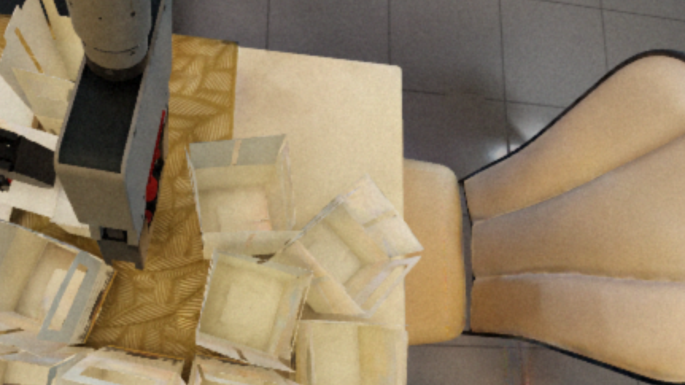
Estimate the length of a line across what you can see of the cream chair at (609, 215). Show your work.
Real size ≈ 44.0 cm
Edge pixels: (585, 362), (637, 54)
Size in the image = √((637 - 585)² + (362 - 54)²) = 312 px
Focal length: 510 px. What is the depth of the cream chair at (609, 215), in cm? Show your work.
Distance = focal length × real size / size in the image = 510 × 44.0 / 312 = 71.9 cm
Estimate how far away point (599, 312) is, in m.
0.71
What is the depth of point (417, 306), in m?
1.01
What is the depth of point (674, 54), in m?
0.65
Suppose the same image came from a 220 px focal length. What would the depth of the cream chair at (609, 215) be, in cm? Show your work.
Distance = focal length × real size / size in the image = 220 × 44.0 / 312 = 31.0 cm
